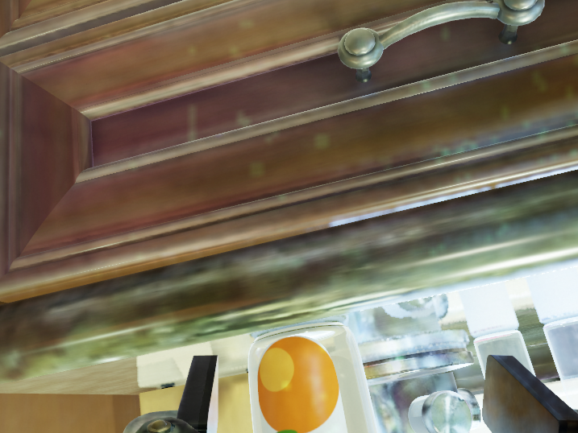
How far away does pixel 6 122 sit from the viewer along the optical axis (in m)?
0.310

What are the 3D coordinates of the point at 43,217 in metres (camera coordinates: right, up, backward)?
(-0.135, -0.001, -0.283)

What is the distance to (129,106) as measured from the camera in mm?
301

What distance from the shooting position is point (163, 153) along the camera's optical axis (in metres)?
0.281

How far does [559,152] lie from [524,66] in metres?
0.048

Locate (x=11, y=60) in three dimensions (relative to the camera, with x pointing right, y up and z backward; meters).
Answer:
(-0.175, 0.098, -0.324)

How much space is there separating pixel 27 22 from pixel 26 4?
1.5 centimetres

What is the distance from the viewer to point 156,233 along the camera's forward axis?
0.268 metres

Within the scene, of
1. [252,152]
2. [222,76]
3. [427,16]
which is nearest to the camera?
[427,16]

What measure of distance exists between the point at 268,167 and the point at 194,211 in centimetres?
4.4

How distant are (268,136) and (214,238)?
0.061m

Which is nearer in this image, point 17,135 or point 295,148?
point 295,148

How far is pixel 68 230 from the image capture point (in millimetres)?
278

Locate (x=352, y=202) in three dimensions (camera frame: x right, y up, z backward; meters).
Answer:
(0.030, 0.007, -0.252)

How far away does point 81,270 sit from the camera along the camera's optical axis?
0.269 m

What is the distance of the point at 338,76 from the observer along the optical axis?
0.945ft

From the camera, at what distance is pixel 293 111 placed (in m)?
0.287

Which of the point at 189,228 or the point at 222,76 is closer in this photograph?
the point at 189,228

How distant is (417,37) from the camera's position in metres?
0.286

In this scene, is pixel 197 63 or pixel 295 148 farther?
pixel 197 63

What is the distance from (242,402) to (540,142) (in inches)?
11.28

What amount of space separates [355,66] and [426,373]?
0.413m

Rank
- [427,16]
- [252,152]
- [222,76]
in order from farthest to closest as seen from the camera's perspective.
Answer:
[222,76], [252,152], [427,16]
